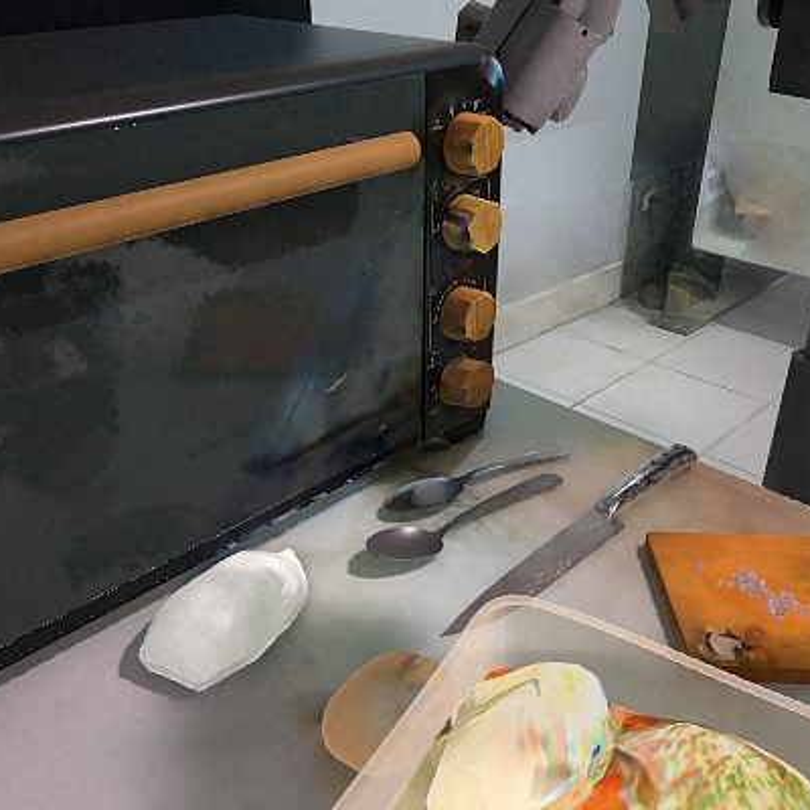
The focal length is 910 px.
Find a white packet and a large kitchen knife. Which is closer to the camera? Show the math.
White packet: at (207, 651), depth ≈ 54.6 cm
Large kitchen knife: at (565, 541), depth ≈ 67.4 cm
Compare the depths: 54.6 < 67.4
Closer to the camera: white packet
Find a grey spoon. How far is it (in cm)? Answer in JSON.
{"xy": [428, 495], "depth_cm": 73.6}
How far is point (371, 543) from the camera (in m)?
0.656
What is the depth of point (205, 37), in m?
0.699
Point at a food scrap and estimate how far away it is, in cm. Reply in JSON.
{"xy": [715, 644], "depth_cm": 55.9}
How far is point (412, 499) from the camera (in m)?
0.730
